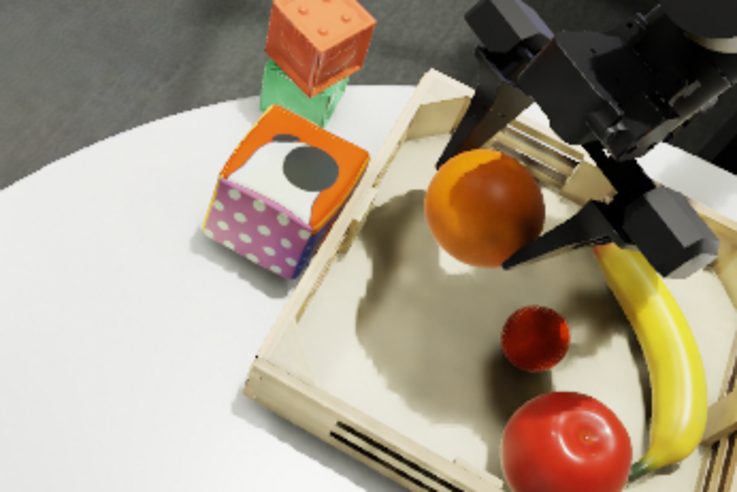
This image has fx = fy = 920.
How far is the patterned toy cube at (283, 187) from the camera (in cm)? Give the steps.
True size ~ 10.5 cm
Opposite edges: (245, 257), (318, 125)
Apparent size = sqrt((318 - 245)**2 + (257 - 125)**2) = 151 px
Depth = focal length * true size / apparent size = 920 * 10.5 / 151 = 64.0 cm
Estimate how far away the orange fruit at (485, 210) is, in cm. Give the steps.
True size ~ 6.6 cm
Opposite edges: (447, 160), (517, 251)
Apparent size = sqrt((517 - 447)**2 + (251 - 160)**2) = 115 px
Depth = focal length * true size / apparent size = 920 * 6.6 / 115 = 52.8 cm
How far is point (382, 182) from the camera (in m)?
0.70
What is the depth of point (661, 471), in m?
0.61
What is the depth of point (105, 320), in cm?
61.1
